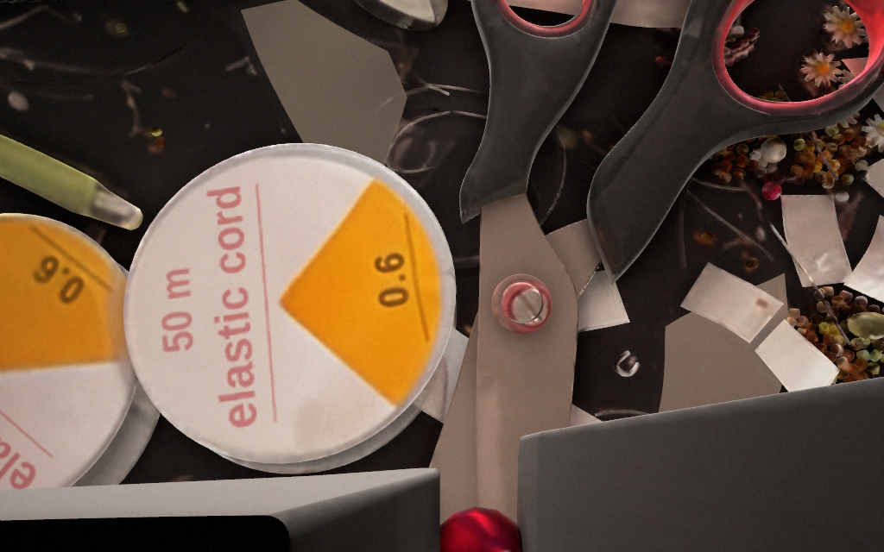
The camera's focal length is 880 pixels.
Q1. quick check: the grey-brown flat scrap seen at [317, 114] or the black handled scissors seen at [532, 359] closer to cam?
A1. the black handled scissors

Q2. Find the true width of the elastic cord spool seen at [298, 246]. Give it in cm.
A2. about 6.4 cm

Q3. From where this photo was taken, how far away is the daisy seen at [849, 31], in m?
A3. about 0.196 m

